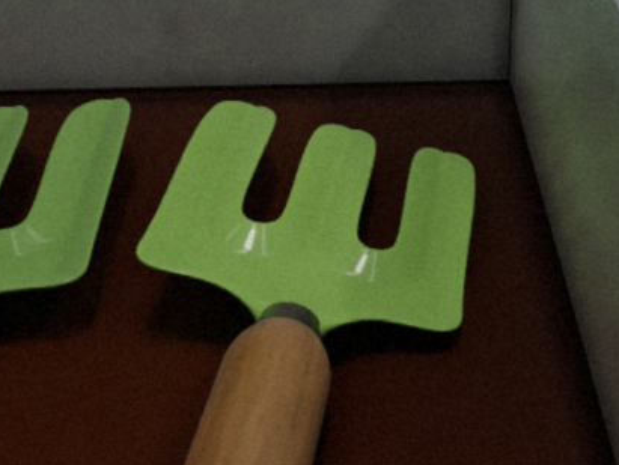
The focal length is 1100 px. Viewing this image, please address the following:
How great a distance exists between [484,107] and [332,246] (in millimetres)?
104

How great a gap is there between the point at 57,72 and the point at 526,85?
14.6 centimetres

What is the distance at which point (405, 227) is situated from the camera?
0.865 ft

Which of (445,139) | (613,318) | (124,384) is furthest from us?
(445,139)

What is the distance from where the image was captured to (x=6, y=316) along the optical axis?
0.261 metres

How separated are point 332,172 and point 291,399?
97 millimetres

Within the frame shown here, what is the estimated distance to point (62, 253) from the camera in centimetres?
26.0

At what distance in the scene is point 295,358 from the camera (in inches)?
8.17

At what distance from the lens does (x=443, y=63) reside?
0.353 m

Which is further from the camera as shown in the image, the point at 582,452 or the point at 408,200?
the point at 408,200

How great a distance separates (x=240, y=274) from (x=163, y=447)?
1.77 inches

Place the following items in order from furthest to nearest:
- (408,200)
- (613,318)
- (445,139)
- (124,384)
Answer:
1. (445,139)
2. (408,200)
3. (124,384)
4. (613,318)

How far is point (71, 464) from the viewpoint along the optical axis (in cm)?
21.7

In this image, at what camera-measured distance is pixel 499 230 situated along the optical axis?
0.915 feet

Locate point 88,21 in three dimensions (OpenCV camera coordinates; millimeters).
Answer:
(-65, -62, 351)

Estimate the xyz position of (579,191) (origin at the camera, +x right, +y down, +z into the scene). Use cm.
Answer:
(5.9, -0.9, 23.8)

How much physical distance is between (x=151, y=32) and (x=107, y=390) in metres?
0.150

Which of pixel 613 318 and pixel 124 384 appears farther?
pixel 124 384

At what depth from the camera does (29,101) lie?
0.358 meters

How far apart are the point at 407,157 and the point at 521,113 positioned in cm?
4.1

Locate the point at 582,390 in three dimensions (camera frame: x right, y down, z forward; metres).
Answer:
(0.057, 0.033, 0.224)

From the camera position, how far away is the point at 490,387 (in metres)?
0.227

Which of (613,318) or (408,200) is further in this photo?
(408,200)
